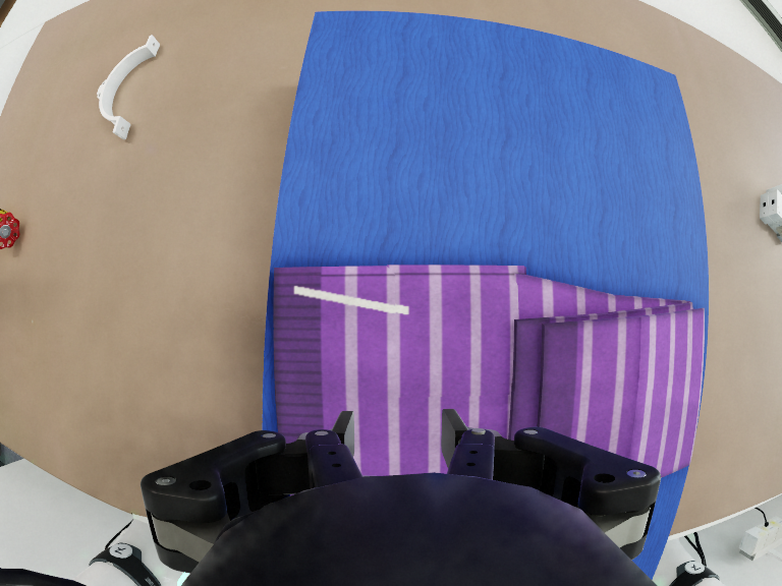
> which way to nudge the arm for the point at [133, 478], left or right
left
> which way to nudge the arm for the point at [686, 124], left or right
right
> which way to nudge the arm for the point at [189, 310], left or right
left
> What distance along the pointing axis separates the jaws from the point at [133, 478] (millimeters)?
~162 millimeters
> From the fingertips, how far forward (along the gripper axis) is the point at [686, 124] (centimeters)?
~6.8 centimeters
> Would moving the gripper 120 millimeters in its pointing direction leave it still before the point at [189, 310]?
yes
